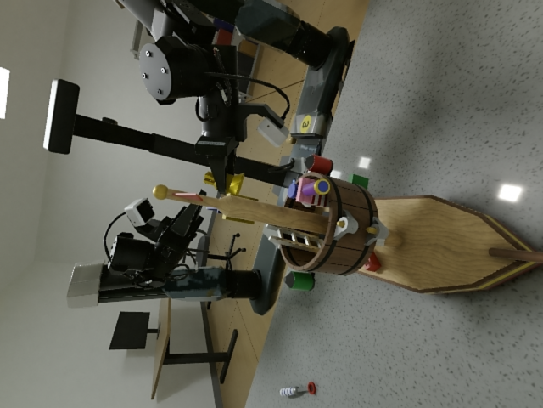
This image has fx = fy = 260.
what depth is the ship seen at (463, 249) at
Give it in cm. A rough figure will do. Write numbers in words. twenty-five centimetres
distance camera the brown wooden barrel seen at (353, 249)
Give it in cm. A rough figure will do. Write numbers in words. twenty-four centimetres
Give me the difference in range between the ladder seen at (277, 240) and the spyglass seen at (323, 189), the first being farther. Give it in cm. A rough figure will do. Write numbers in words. seven centimetres
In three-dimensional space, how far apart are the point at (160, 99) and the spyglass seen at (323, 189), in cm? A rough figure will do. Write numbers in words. twenty-three centimetres
